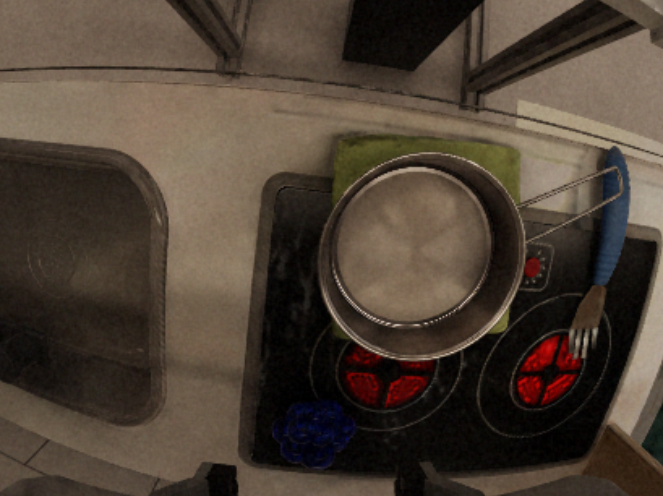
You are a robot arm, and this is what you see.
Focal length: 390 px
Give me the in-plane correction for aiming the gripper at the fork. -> right by 18.3 centimetres and up by 10.8 centimetres
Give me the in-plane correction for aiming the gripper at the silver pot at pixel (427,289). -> right by 6.0 centimetres and up by 8.0 centimetres
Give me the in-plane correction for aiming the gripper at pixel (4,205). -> left by 26.7 centimetres and up by 13.3 centimetres
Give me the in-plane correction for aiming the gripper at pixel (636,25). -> right by 30.7 centimetres and up by 30.3 centimetres
